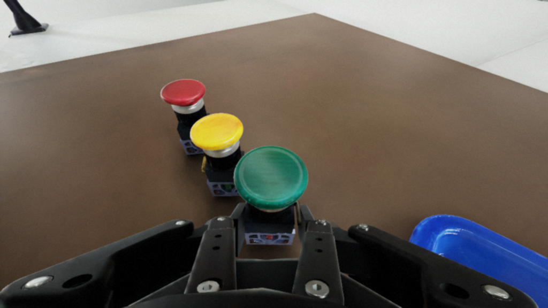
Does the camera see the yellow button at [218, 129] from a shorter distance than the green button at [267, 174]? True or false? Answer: False.
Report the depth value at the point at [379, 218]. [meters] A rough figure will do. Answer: Approximately 0.18 m.
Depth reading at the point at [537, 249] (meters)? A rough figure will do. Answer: Approximately 0.16 m.
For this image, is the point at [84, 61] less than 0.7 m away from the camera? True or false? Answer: True.
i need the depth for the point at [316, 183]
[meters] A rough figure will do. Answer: Approximately 0.21 m.
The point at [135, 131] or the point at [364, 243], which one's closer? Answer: The point at [364, 243].
